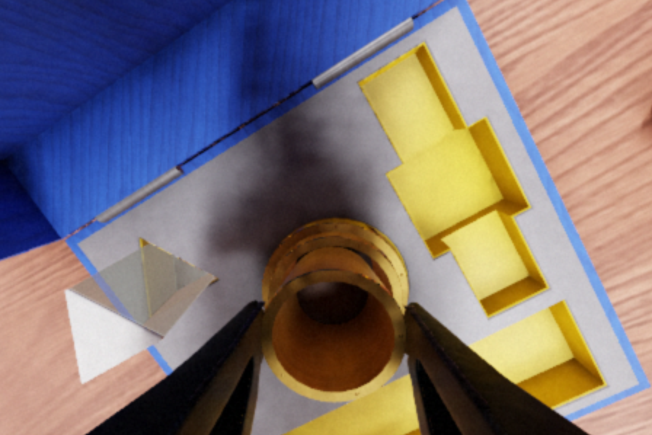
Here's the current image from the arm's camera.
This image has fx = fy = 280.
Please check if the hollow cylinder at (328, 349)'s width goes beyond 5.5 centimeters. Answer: Nope
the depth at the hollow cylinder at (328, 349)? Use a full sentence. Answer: Looking through the camera, the hollow cylinder at (328, 349) is about 9.8 centimeters away.
